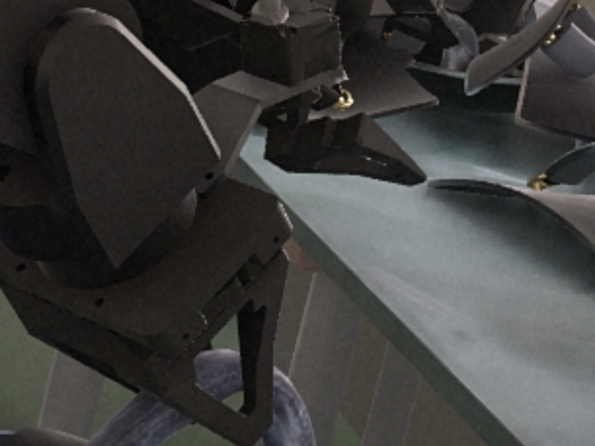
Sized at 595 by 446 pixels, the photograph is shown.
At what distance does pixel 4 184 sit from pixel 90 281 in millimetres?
47

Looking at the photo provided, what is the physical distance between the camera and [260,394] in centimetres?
101.2

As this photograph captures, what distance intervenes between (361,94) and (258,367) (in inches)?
38.52

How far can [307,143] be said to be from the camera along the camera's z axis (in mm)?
1609

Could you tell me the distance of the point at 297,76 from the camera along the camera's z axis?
0.992 metres

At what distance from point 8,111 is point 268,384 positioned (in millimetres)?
173

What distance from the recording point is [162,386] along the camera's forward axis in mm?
954

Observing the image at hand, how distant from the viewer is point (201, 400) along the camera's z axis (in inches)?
38.63

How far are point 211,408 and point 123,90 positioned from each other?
13.7 cm

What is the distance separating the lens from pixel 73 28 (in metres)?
0.884

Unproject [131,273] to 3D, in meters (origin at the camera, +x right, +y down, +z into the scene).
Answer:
(-0.053, 0.016, 0.946)

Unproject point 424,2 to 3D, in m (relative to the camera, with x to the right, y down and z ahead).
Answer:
(0.066, -0.115, 1.546)

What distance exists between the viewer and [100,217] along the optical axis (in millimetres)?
911

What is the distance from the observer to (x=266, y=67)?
997 mm

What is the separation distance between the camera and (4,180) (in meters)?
0.925

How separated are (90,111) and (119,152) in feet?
0.064

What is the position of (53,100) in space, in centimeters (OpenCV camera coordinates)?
(-7.3, -3.7, 88.4)

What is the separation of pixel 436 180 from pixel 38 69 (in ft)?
3.220
